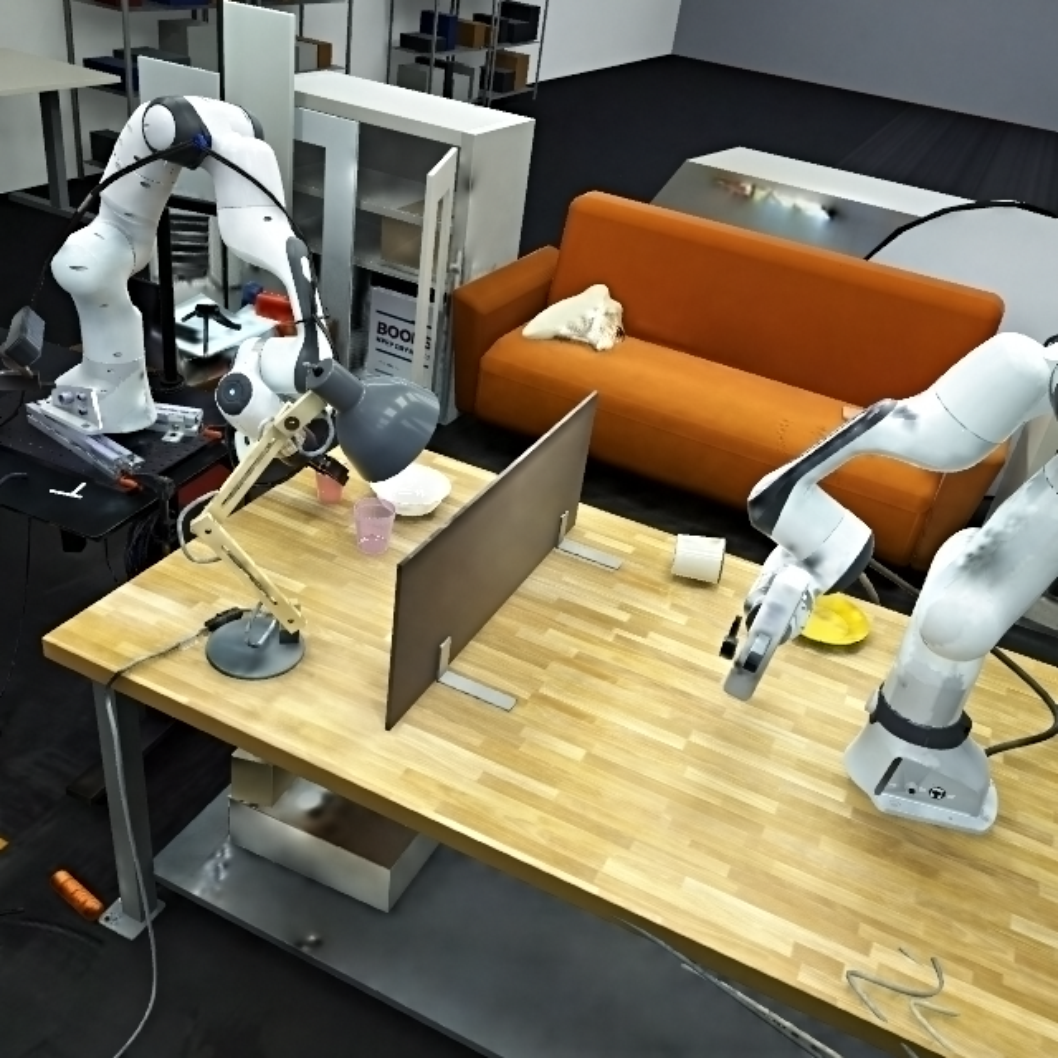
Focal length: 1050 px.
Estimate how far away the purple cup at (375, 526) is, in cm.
198.5
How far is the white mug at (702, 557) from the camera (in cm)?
191.1
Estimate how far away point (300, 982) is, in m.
1.962
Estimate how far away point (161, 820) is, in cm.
223.9
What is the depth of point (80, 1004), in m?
1.870
